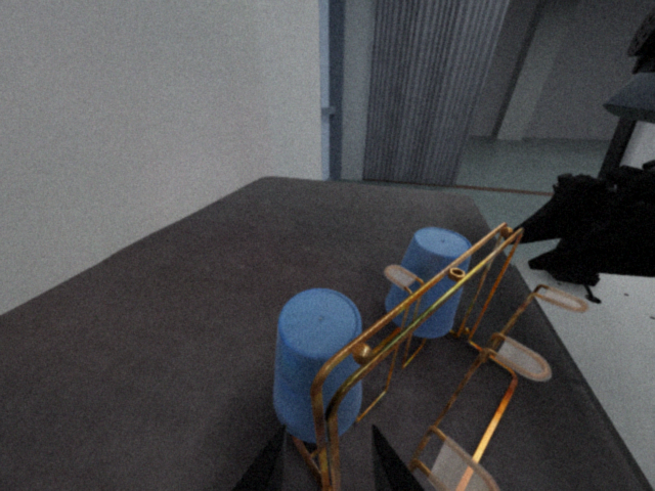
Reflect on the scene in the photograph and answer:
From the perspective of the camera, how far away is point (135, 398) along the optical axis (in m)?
0.247

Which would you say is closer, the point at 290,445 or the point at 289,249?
the point at 290,445

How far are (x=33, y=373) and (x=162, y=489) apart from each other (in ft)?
0.758

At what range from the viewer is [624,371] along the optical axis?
26.9cm

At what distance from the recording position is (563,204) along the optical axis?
0.732ft

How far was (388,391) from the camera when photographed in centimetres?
25.2

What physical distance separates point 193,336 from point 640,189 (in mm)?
482

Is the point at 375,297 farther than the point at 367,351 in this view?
Yes

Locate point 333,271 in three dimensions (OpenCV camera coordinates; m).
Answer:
(0.010, 0.049, 0.425)

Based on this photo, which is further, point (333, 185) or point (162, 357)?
point (333, 185)

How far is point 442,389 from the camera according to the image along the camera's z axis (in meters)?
0.253

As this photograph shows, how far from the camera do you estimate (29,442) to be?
8.51 inches

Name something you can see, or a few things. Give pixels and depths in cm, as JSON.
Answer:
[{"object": "gold wire cup rack", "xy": [450, 461], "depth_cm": 9.7}]

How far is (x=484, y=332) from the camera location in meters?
0.313

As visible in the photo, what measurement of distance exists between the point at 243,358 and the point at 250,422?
7.3 centimetres

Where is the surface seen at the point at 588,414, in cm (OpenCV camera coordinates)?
(26.5, 17.2, 23.2)

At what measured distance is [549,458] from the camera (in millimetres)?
204

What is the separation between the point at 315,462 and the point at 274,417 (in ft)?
0.180
